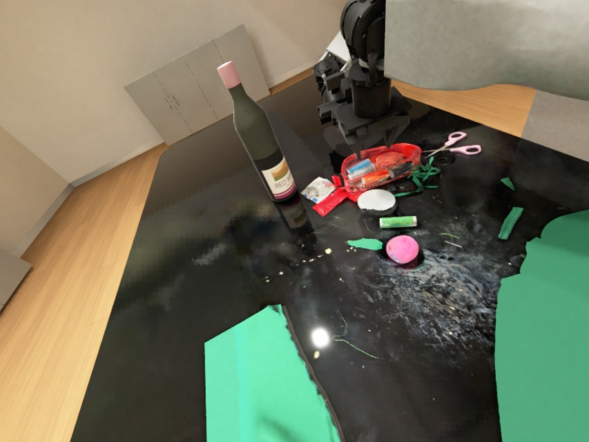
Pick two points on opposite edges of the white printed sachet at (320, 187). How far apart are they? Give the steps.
Actual span ≈ 6.8 cm
Opposite edges: (308, 198), (329, 180)
Span in the image = sqrt((329 - 308)^2 + (198 - 180)^2) = 28 px
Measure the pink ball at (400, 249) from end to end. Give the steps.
Actual span ≈ 4.5 cm
Opposite edges: (391, 259), (413, 238)
Span in the image = sqrt((413 - 391)^2 + (259 - 238)^2) = 30 px
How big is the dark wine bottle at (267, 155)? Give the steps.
Actual span ≈ 25.5 cm
Opposite edges: (233, 87), (289, 198)
Span in the image = sqrt((289 - 233)^2 + (198 - 87)^2) = 124 px
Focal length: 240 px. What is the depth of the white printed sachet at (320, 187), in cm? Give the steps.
Depth = focal length * actual span / span in the image = 240 * 6.8 / 28 = 58.3 cm
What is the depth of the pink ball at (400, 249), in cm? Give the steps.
Depth = focal length * actual span / span in the image = 240 * 4.5 / 30 = 36.0 cm
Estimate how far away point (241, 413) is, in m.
0.306
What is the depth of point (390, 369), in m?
0.289
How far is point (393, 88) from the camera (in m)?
0.410
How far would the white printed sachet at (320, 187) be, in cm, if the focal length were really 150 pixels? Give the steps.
Depth = focal length * actual span / span in the image = 150 * 6.8 / 28 = 36.4 cm
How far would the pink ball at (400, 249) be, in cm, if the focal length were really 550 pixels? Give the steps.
Depth = focal length * actual span / span in the image = 550 * 4.5 / 30 = 82.5 cm
